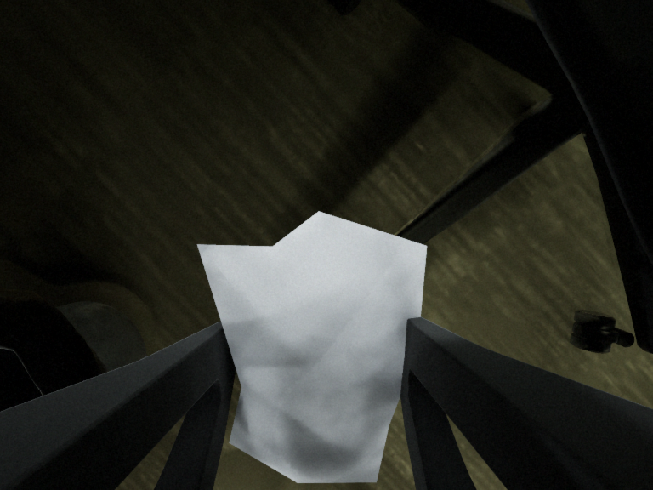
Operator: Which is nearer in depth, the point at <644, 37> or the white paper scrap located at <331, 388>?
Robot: white paper scrap located at <331, 388>
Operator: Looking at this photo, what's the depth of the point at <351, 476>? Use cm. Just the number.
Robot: 10.6
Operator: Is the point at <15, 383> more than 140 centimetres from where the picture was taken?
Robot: no
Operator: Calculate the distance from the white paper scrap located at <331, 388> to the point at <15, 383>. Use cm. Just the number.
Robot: 67.7
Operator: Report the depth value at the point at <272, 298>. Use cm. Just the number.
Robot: 8.4
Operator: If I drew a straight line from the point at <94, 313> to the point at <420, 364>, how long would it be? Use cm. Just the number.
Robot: 61.3
